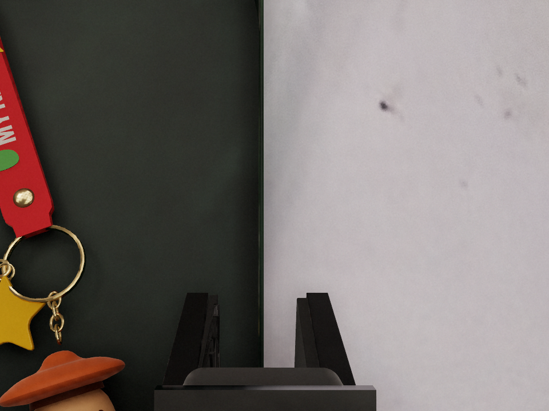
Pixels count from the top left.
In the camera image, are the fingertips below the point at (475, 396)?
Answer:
No
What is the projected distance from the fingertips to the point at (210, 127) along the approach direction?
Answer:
7.3 cm
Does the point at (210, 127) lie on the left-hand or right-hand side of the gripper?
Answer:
Left
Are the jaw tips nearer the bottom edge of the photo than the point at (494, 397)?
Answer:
No
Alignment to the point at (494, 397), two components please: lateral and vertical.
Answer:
Right 8.3 cm / down 3.4 cm
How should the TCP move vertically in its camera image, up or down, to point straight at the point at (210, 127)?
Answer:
Up
